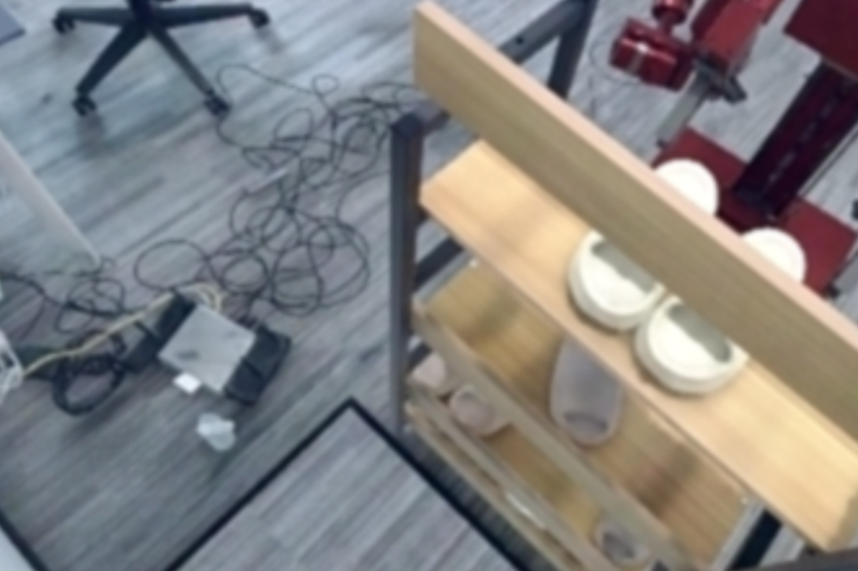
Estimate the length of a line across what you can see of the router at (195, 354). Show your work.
Physical size ≈ 19.4 cm
Edges: (183, 388), (211, 310)
Size in pixels = √((211 − 183)² + (388 − 310)²) = 83 px
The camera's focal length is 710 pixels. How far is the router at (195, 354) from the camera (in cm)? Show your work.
Distance from the camera = focal length × physical size / size in pixels = 710 × 19.4 / 83 = 166.0 cm
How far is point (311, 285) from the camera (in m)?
1.878
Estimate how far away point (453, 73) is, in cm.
59.8
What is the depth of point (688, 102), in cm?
88.2
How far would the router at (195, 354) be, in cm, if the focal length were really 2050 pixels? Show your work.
Distance from the camera = focal length × physical size / size in pixels = 2050 × 19.4 / 83 = 479.2 cm
